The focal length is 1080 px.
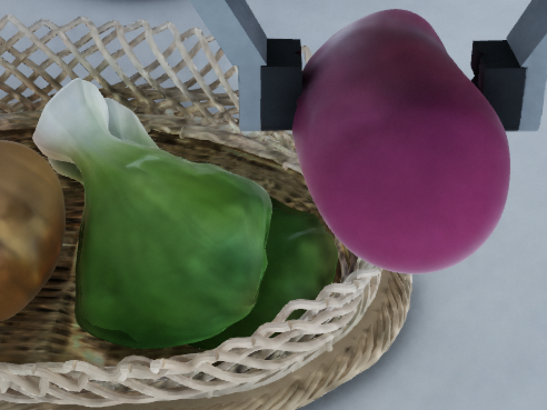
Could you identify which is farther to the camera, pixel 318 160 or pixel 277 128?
pixel 277 128

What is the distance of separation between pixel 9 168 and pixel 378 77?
0.945 ft

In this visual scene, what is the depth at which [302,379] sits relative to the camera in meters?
0.470

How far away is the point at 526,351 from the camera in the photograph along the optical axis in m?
0.495

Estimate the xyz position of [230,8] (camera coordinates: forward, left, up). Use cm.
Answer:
(23.4, 0.9, 4.3)

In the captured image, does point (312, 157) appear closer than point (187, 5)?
Yes

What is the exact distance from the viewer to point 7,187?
475 millimetres

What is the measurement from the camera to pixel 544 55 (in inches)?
9.44

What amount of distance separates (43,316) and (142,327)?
0.209 feet

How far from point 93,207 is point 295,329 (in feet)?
0.405

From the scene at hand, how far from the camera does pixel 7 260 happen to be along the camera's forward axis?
0.464 metres

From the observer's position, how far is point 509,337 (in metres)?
0.502

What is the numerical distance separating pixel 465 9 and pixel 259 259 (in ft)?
1.023

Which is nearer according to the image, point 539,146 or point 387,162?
point 387,162

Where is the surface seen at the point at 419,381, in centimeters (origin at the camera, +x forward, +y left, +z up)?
(48.4, -6.6, -8.0)

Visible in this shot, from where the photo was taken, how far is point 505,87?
0.244 metres

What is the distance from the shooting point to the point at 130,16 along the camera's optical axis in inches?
27.72
